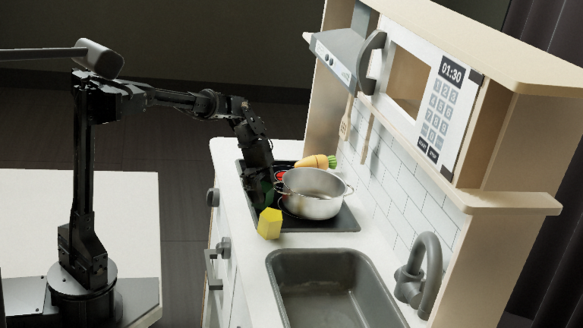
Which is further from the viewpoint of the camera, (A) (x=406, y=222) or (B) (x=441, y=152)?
(A) (x=406, y=222)

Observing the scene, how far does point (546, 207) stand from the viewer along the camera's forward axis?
570 millimetres

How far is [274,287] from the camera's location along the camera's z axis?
2.606 feet

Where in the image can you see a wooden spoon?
(363, 156)

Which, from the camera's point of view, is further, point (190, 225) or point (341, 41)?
point (190, 225)

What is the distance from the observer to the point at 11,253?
0.977 metres

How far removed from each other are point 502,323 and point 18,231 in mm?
1377

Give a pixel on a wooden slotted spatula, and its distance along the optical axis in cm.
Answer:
(346, 124), 110.3 cm

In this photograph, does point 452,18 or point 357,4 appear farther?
point 357,4

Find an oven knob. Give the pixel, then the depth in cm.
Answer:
(224, 247), 96.4 cm

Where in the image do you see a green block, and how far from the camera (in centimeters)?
(270, 193), 99.0 centimeters

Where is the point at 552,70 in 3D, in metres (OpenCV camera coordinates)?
(0.259, -0.092, 0.539)

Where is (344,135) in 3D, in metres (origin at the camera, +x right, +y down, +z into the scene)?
(0.108, -0.058, 1.114)

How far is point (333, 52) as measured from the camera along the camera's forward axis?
0.944 m

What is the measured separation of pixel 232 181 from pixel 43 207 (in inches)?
15.76

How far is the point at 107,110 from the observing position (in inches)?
27.50

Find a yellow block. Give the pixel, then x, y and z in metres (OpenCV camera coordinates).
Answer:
(272, 216), at (-0.032, 0.086, 0.901)

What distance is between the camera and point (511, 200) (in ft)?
1.881

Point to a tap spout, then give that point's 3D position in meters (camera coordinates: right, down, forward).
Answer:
[423,244], at (0.183, 0.111, 0.751)

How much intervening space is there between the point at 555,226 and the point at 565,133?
1.121m

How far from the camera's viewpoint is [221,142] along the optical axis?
1.232 metres

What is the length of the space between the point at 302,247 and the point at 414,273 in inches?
7.73

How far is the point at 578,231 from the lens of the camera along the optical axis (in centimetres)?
145.3
